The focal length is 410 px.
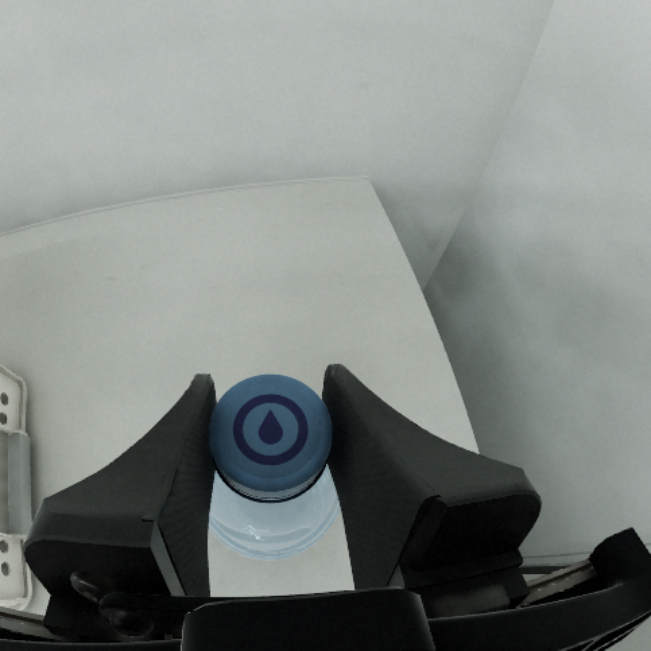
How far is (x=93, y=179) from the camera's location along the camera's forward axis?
1.026 ft

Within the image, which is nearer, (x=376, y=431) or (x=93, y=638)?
(x=93, y=638)

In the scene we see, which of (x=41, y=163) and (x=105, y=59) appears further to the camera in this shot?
(x=41, y=163)

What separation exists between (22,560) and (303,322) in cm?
26.8

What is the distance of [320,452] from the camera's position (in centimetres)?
9.3

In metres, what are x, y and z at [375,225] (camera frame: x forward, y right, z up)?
(0.373, 0.048, 0.093)

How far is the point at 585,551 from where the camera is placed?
308 millimetres

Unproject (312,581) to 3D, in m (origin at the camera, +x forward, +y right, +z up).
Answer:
(0.216, -0.003, -0.156)

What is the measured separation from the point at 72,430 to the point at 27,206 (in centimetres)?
23.1

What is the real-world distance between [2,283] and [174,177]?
19.3cm

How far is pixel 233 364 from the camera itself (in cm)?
28.3

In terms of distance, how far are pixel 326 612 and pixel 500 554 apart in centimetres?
4.9

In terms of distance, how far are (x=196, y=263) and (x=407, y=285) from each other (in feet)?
0.585

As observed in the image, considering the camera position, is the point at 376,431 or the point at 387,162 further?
the point at 387,162

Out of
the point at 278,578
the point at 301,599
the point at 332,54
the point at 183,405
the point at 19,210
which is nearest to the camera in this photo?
the point at 301,599

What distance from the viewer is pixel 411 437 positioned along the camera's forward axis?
7.5 cm

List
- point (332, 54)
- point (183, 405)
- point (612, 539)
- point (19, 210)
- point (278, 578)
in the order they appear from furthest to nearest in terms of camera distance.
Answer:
point (19, 210) > point (332, 54) > point (278, 578) > point (183, 405) > point (612, 539)

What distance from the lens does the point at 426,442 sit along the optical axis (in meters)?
0.072

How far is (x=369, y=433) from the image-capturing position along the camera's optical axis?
0.256 ft

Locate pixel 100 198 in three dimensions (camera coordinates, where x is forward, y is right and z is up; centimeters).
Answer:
(33.3, -20.9, 12.6)

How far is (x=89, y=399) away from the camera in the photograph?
9.91 inches

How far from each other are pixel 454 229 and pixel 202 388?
19.39 inches

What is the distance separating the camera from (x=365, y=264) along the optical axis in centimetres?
34.6
